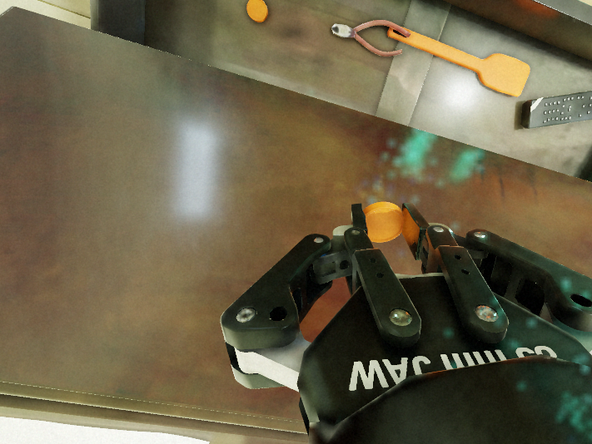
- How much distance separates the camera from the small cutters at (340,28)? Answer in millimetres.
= 364
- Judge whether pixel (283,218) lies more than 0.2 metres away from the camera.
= Yes.
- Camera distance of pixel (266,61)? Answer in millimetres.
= 417
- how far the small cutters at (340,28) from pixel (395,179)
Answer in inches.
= 11.2
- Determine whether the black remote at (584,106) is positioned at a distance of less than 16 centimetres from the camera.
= No.
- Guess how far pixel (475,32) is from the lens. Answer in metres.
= 0.327
